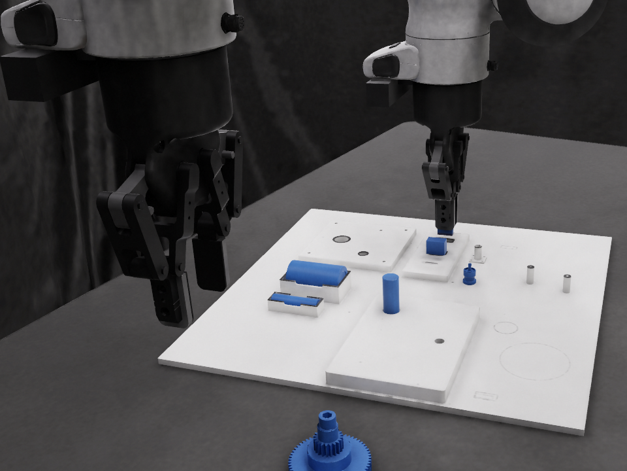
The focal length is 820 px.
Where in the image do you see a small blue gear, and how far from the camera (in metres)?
[327,445], 0.596 metres

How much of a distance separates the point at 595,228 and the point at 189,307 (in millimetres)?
639

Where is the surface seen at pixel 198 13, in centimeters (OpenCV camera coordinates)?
(-6.2, -11.9, 44.1)

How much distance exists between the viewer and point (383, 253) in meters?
0.93

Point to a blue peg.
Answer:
(391, 301)

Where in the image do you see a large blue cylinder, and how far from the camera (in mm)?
[313, 271], 849 mm

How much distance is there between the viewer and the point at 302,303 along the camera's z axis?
0.82m

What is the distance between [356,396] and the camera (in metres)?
0.70

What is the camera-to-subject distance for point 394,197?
112.8 centimetres

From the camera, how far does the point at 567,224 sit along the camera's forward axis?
3.319 ft

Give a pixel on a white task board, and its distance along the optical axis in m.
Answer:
[475, 350], 0.746 m

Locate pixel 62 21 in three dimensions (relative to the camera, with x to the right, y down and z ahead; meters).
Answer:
(-0.138, -0.117, 0.458)

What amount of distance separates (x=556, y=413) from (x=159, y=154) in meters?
0.39

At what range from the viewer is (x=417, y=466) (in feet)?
2.01

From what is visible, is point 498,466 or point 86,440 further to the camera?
point 86,440

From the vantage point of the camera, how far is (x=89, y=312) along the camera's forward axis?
0.87 meters

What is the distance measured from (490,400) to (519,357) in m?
0.07

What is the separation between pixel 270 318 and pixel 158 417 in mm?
171

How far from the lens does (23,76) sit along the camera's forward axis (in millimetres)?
470

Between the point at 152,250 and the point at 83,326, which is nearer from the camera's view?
the point at 152,250

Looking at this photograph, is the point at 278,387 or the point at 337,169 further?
the point at 337,169
